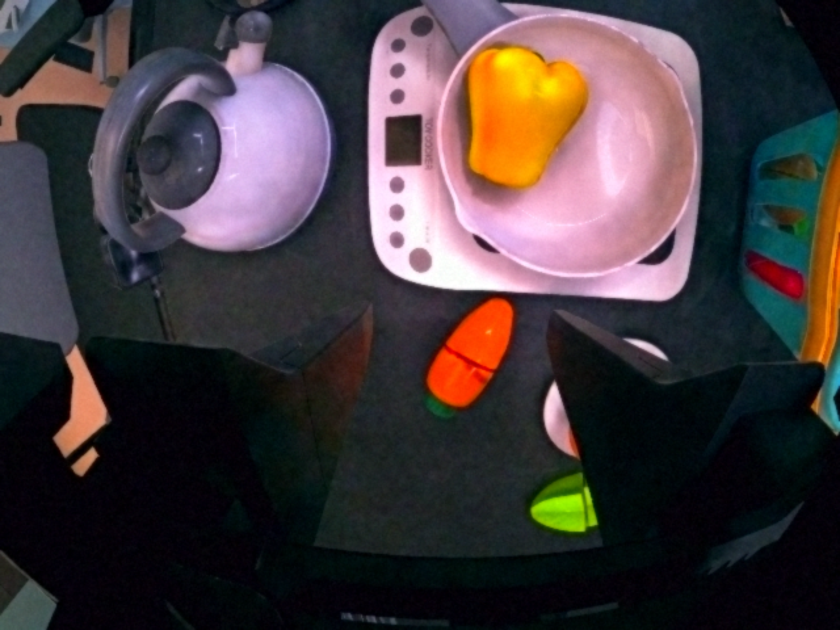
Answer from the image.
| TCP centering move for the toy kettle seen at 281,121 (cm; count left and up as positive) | (8.4, 6.7) |
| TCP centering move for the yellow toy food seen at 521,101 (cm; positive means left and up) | (-2.2, 6.9) |
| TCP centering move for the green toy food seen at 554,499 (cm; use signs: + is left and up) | (-8.7, -18.3) |
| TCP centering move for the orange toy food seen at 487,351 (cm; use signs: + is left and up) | (-2.2, -5.7) |
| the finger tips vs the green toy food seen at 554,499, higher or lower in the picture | higher |
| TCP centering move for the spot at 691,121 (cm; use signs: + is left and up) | (-10.5, 7.6) |
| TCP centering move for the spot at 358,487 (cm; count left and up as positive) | (7.0, -21.8) |
